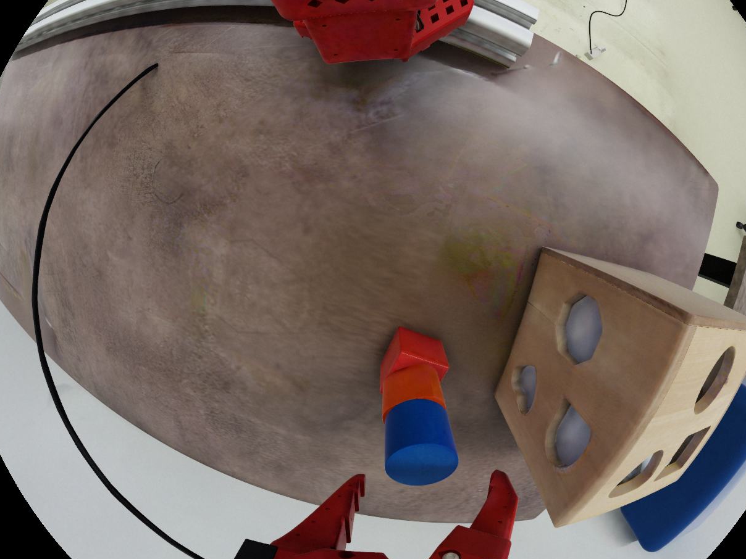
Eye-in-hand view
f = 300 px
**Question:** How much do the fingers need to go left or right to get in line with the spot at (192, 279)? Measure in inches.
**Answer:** 6.6 in left or so.

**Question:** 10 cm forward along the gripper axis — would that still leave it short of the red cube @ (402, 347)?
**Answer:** no

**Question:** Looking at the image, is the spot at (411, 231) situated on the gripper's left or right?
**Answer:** Confirmed: right.

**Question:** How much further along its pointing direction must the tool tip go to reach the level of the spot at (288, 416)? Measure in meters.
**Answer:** Still 0.124 m.

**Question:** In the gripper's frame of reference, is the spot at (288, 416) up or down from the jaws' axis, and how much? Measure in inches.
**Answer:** The gripper should go 1.2 in down.

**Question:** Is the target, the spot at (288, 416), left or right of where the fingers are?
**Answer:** Left, that's it.

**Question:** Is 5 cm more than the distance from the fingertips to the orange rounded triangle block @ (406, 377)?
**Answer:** no

